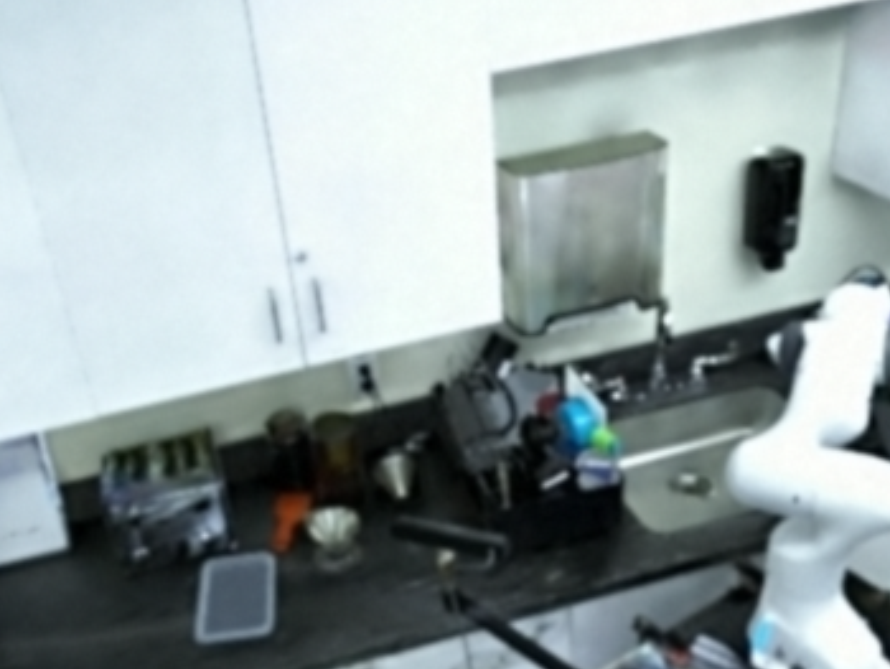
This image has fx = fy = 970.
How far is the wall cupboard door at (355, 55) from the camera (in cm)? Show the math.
Real size: about 39.6 cm
Endpoints: (257, 72), (487, 34)
Size in the image = sqrt((487 - 257)^2 + (72 - 34)^2) = 233 px
Depth = focal length * real size / size in the image = 970 * 39.6 / 233 = 164.9 cm
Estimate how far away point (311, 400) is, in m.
2.27
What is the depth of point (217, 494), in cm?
200.7
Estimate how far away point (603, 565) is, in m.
1.91
